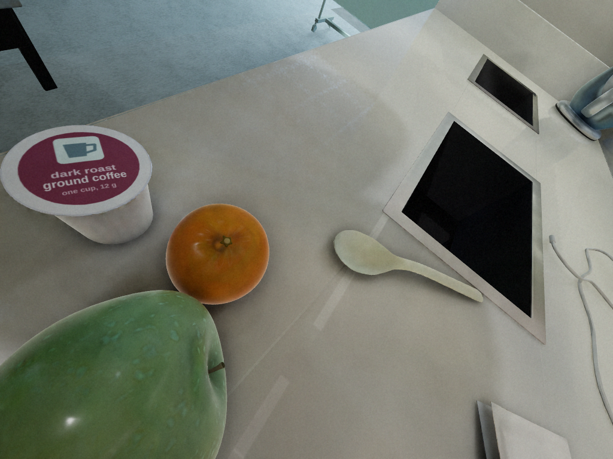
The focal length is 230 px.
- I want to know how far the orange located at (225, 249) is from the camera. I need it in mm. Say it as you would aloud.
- one hundred nine millimetres
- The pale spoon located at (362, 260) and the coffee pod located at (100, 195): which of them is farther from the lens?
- the pale spoon
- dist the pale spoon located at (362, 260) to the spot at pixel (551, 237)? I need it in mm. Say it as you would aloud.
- two hundred seventy-four millimetres
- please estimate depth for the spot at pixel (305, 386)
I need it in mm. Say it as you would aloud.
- one hundred thirty-two millimetres
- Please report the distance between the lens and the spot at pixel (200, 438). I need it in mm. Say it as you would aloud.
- sixty-six millimetres
